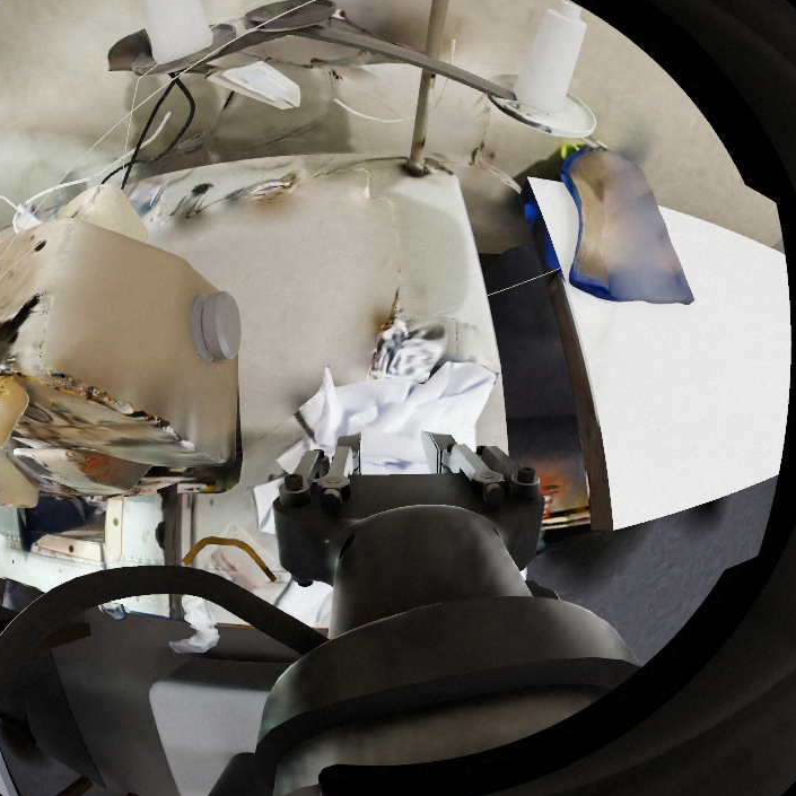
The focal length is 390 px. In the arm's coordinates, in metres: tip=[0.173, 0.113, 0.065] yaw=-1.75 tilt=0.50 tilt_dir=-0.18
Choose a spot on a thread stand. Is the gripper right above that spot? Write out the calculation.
Thread stand: pixel (129, 49)
Spot straight below the gripper: (387, 450)
Error right in the image ≈ -0.244 m
Error up in the image ≈ 0.325 m
Image right, in the arm's axes = (cos(yaw), sin(yaw)) = (cos(-1.75), sin(-1.75)) = (-0.178, -0.984)
Image up, in the arm's axes = (-sin(yaw), cos(yaw)) = (0.984, -0.178)
Move = error right × image right + error up × image up = -0.244 × (-0.178, -0.984) + 0.325 × (0.984, -0.178) = (0.363, 0.182) m
New position = tip + move = (0.173, 0.113) + (0.363, 0.182) = (0.536, 0.295) m
Distance to move = √(0.363² + 0.182²) = 0.406 m
Lined up (within 0.02 m)? 0.406 ≥ 0.02, so no
